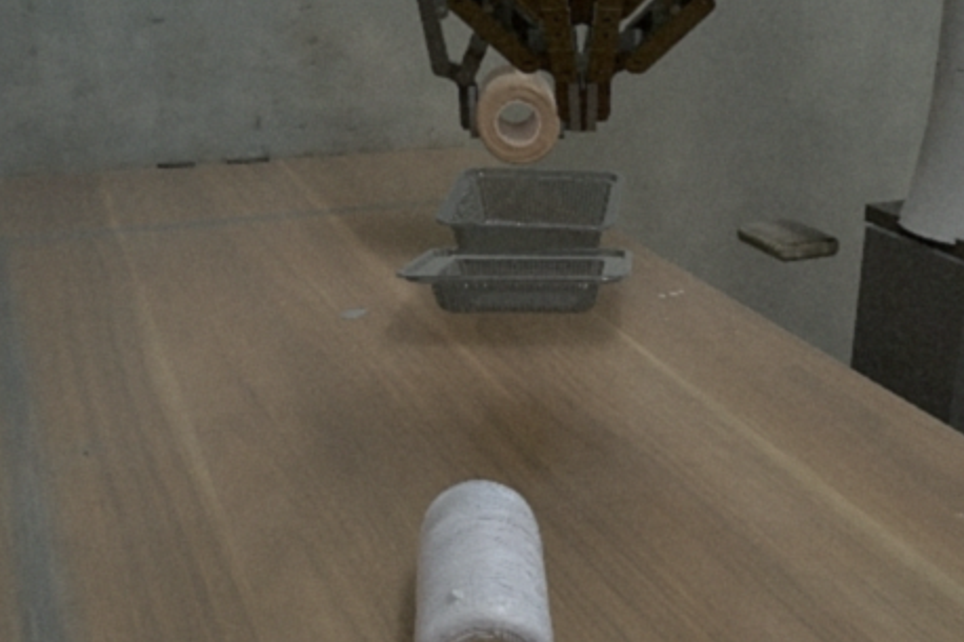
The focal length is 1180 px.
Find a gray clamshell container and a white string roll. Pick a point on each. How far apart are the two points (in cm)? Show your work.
Gray clamshell container: at (533, 264), depth: about 87.1 cm
White string roll: at (468, 531), depth: about 44.9 cm
Gap in the image plane: about 14.2 cm
Depth gap = 87.1 - 44.9 = 42.2 cm
Total distance = sqrt(gap in the image plane^2 + depth gap^2) = sqrt(14.2^2 + 42.2^2) = 44.5 cm
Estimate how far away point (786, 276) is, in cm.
158.9
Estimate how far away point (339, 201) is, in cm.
109.2
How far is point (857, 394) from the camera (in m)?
0.71
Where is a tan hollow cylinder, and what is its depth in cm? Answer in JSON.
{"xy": [533, 144], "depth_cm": 83.8}
